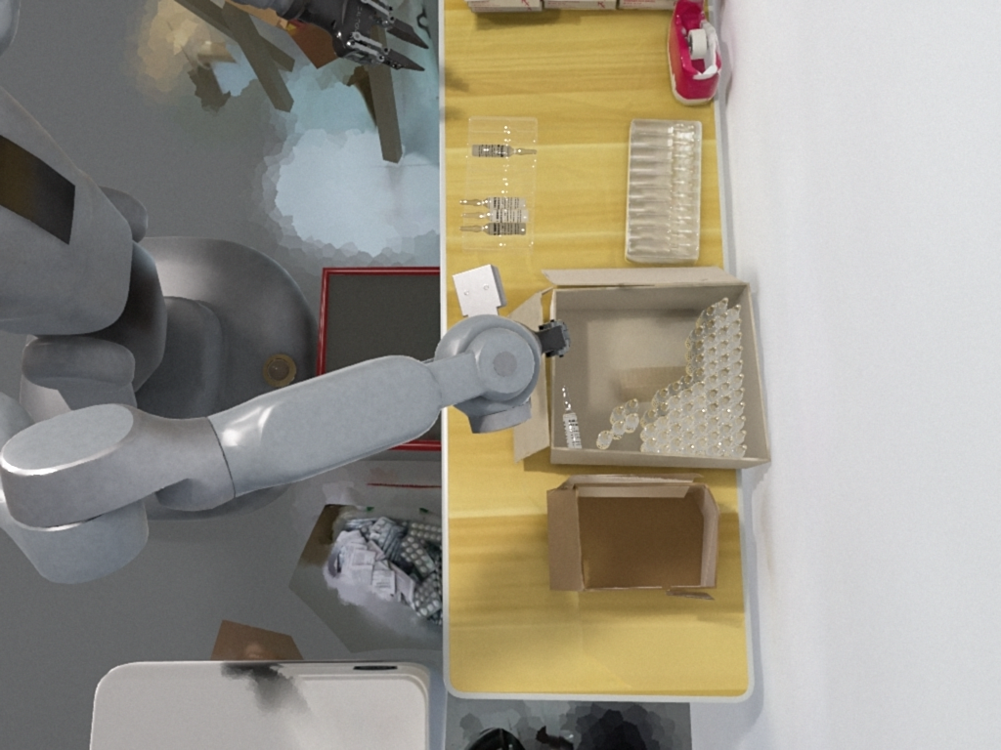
Operator: Planning a pinch grasp on the small brown cardboard box at (633,538): how wide is it?
Robot: 0.21m
Operator: What's the z-distance of the clear plastic vial tray at (497,170) from the camera?
Robot: 1.40m
Operator: Between the tape dispenser at (692,78) and the small brown cardboard box at (633,538), what's the distance?
Robot: 0.64m
